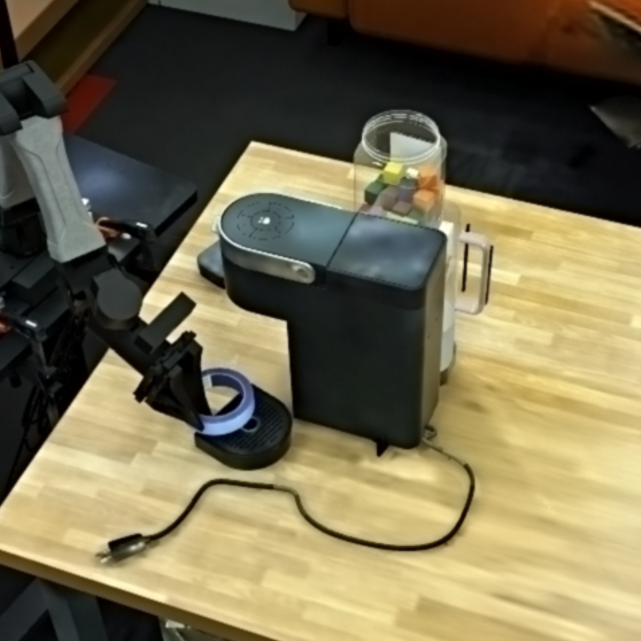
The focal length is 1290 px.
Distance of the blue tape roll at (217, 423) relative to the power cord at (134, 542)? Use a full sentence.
The power cord at (134, 542) and the blue tape roll at (217, 423) sit about 0.19 m from each other.
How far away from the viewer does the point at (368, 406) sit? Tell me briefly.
The point at (368, 406) sits 1.75 m from the camera.
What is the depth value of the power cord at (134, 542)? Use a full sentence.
Measured from the camera, the power cord at (134, 542) is 1.67 m away.
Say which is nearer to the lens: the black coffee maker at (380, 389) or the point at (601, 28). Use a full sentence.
Between the black coffee maker at (380, 389) and the point at (601, 28), the lens is nearest to the black coffee maker at (380, 389).
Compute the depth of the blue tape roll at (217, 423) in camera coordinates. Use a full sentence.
Measured from the camera, the blue tape roll at (217, 423) is 1.73 m away.
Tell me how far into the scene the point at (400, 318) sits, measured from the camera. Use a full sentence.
Relative to the camera, the point at (400, 318) sits at a depth of 1.61 m.
